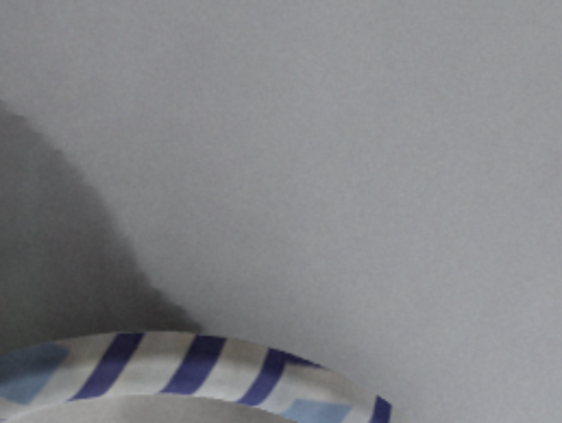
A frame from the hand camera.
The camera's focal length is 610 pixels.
* **point column 303, row 177 range from camera:** 13.9 cm
* **closest between point column 502, row 14 and point column 123, row 373:** Point column 123, row 373
* **3D distance between point column 364, row 7 and point column 107, row 234:** 7.4 cm
* **distance between point column 123, row 373 and point column 502, row 14:** 10.8 cm
* **point column 107, row 234 z distance from camera:** 13.1 cm
* **lens-to-point column 46, row 256 distance:** 12.8 cm
